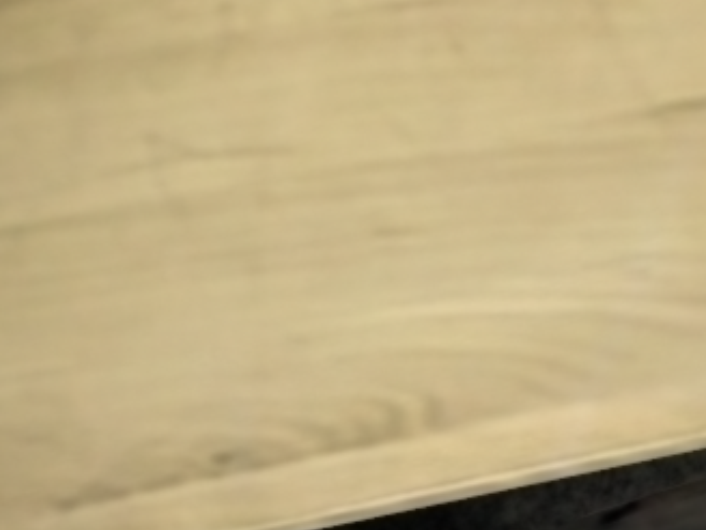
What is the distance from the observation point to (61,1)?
443mm

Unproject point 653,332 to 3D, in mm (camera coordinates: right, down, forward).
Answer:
(88, 20, 490)

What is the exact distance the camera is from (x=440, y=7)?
0.452 meters

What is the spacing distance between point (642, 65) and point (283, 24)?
0.327ft

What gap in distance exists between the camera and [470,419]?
1.618ft

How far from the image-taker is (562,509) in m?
1.484

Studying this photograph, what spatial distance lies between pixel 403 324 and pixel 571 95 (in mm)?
80

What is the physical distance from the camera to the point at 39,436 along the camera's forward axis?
482 millimetres

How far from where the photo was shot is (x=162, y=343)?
1.562ft

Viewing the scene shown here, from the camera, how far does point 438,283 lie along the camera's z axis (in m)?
0.478

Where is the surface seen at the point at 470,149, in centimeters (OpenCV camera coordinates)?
(3.2, -3.2, 46.6)

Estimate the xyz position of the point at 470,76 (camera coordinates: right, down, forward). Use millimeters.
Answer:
(32, -51, 459)

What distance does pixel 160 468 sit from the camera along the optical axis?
48.9cm

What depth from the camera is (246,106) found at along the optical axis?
17.96 inches

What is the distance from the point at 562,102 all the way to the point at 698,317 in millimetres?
79
